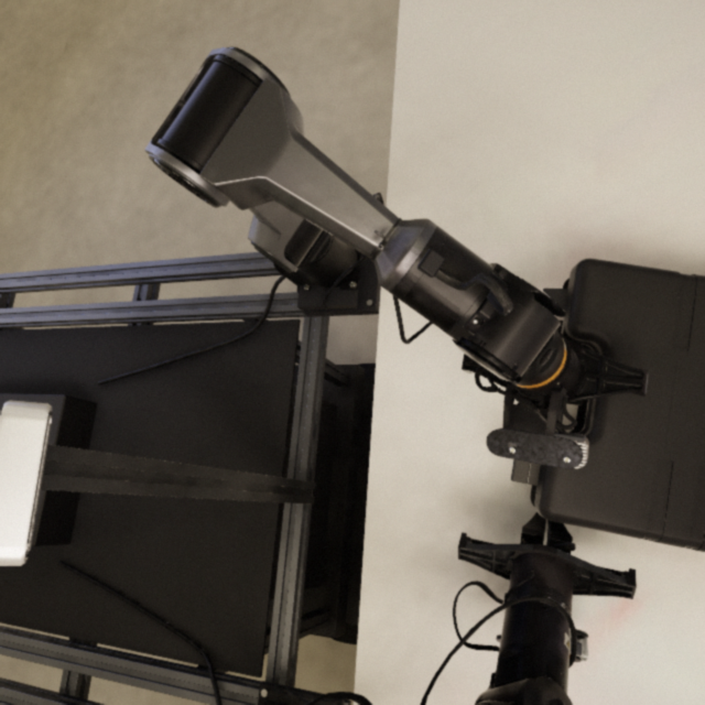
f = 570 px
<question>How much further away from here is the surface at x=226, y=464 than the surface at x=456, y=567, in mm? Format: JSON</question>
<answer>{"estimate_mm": 171}</answer>
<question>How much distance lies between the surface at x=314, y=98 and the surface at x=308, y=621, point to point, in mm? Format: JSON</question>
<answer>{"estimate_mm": 1573}</answer>
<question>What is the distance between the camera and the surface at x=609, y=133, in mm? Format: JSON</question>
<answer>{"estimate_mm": 743}</answer>
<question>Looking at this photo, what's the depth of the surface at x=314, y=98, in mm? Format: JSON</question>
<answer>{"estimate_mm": 1887}</answer>
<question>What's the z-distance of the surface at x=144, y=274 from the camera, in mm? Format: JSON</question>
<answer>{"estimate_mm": 973}</answer>
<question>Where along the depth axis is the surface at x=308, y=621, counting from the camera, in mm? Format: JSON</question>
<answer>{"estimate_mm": 1115}</answer>
